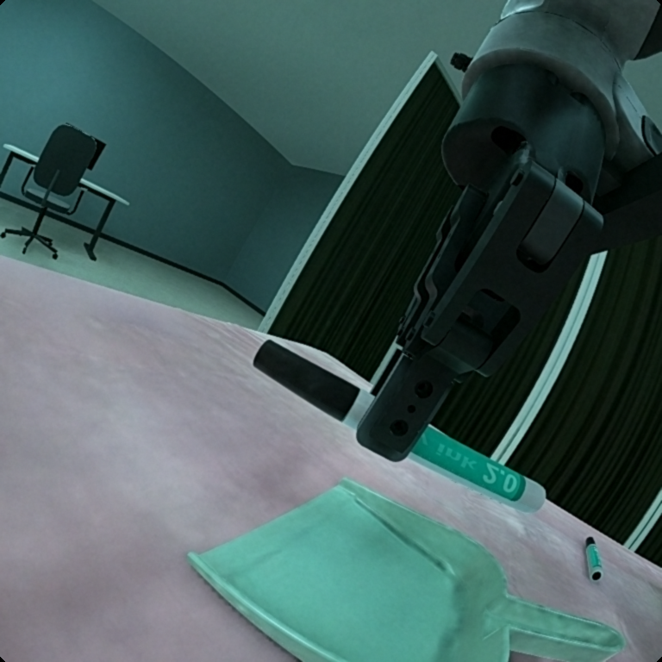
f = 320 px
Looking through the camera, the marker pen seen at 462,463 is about 11.8 cm away.
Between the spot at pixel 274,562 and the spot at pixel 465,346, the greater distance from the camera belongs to the spot at pixel 274,562.
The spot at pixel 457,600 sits 12.9 cm from the camera.
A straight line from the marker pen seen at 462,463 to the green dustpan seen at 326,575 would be 8.3 cm long.
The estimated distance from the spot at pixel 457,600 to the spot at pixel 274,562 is 11.3 cm.
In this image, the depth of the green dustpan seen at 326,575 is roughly 12.0 cm.
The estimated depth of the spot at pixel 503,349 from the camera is 8.1 cm.
